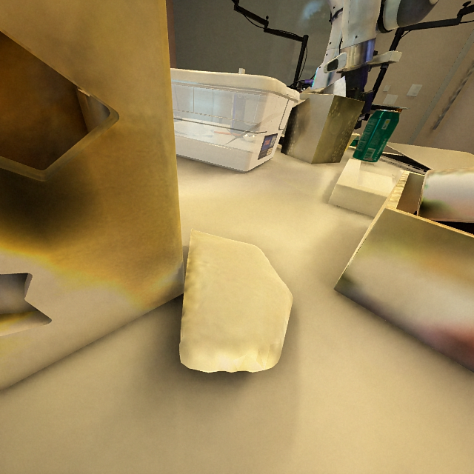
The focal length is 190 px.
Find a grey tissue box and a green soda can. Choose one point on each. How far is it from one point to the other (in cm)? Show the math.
Grey tissue box: at (321, 133), depth ≈ 39.7 cm
Green soda can: at (375, 126), depth ≈ 46.5 cm
Difference across the image ≈ 17.4 cm
Depth difference = 46.5 − 39.7 = 6.8 cm
Total distance = √(difference across the image² + depth difference²) = √(17.4² + 6.8²) = 18.7 cm
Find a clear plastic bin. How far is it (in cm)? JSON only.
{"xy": [240, 132], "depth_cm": 27.4}
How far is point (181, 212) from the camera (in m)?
0.189
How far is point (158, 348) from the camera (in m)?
0.087
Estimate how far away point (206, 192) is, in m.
0.237
